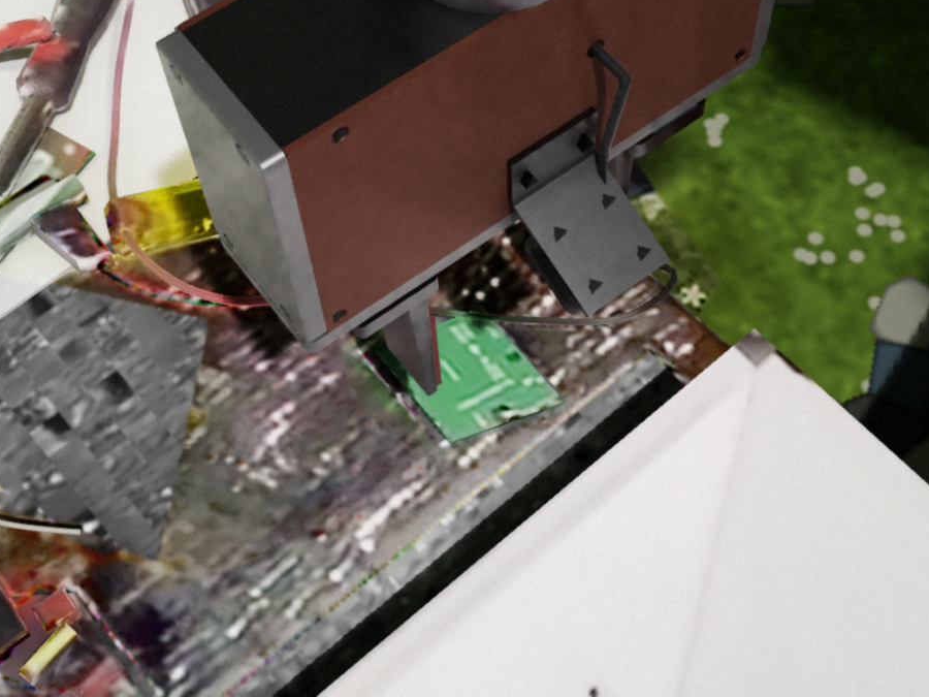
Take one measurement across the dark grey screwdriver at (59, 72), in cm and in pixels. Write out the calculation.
Actual size ≈ 2.1 cm
Opposite edges: (28, 57), (78, 81)
Apparent size = sqrt((78 - 28)^2 + (81 - 57)^2) = 55 px
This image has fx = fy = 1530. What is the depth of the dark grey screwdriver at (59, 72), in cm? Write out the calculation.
Distance from the camera = focal length * actual size / apparent size = 1530 * 2.1 / 55 = 58.4 cm
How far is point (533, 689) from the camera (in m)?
0.471
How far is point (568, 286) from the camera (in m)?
0.388
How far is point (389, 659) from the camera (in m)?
0.456
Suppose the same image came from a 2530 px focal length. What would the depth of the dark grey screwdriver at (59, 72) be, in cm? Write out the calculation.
Distance from the camera = focal length * actual size / apparent size = 2530 * 2.1 / 55 = 96.6 cm
